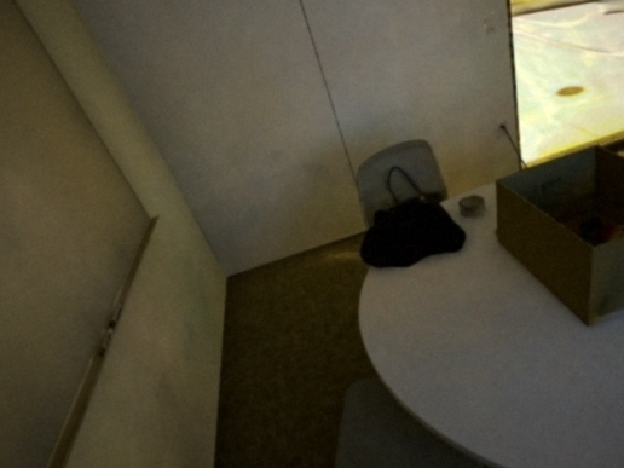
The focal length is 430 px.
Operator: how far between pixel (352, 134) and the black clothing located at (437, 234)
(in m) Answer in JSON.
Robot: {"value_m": 1.42}
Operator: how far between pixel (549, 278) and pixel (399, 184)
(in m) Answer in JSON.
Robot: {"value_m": 0.94}
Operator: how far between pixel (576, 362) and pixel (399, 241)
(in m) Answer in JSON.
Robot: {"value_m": 0.72}
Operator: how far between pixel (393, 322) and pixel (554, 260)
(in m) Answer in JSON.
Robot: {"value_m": 0.53}
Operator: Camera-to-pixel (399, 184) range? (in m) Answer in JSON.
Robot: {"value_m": 2.13}
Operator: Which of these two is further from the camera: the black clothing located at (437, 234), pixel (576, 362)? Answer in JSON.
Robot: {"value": "black clothing located at (437, 234)"}
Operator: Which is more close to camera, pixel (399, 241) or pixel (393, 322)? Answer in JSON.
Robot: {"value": "pixel (393, 322)"}
